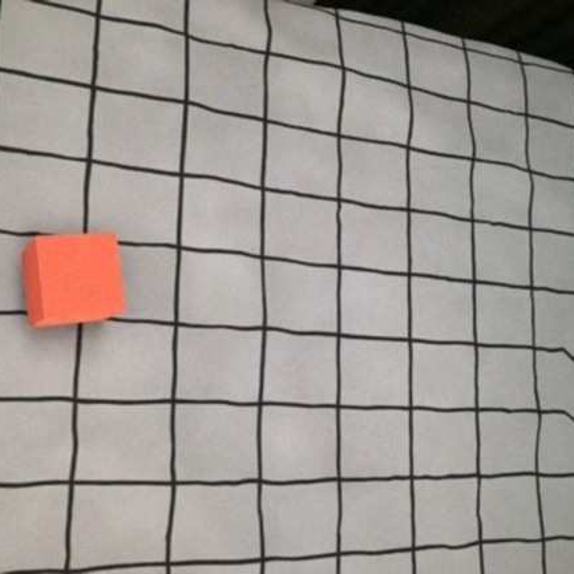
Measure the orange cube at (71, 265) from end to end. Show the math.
Actual size ≈ 4.1 cm
Edges: (68, 233), (77, 322)
Size in the image = √((77 - 68)² + (322 - 233)²) = 89 px
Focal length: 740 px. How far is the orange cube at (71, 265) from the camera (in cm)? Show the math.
Distance from the camera = focal length · actual size / size in the image = 740 · 4.1 / 89 = 34.1 cm
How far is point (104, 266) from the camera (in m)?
0.324
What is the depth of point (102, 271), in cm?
32.3
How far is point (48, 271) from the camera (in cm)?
31.4
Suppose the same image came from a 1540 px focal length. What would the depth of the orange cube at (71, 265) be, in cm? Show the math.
Distance from the camera = focal length · actual size / size in the image = 1540 · 4.1 / 89 = 70.9 cm
